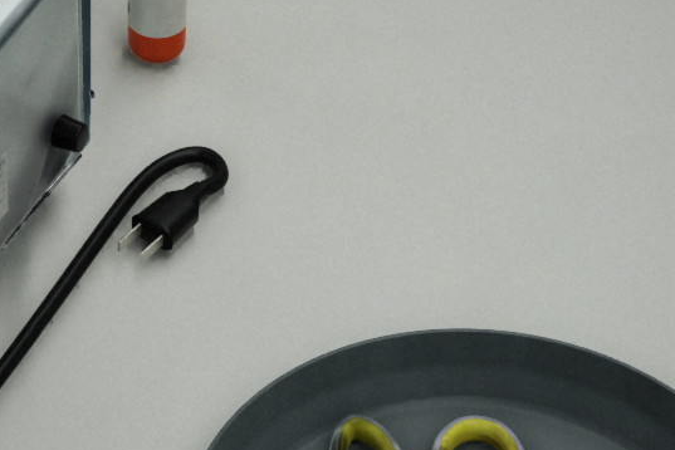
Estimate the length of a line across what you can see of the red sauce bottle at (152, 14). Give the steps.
True size ~ 2.9 cm
Edges: (126, 14), (186, 14)
Apparent size = 186 - 126 = 60 px
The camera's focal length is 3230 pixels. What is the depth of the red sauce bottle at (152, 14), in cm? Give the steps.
Distance from the camera = focal length * true size / apparent size = 3230 * 2.9 / 60 = 156.1 cm
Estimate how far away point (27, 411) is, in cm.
141.3
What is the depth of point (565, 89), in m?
1.591
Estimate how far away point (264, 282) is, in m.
1.480
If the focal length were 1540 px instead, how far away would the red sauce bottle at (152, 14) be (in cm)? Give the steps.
Distance from the camera = focal length * true size / apparent size = 1540 * 2.9 / 60 = 74.4 cm
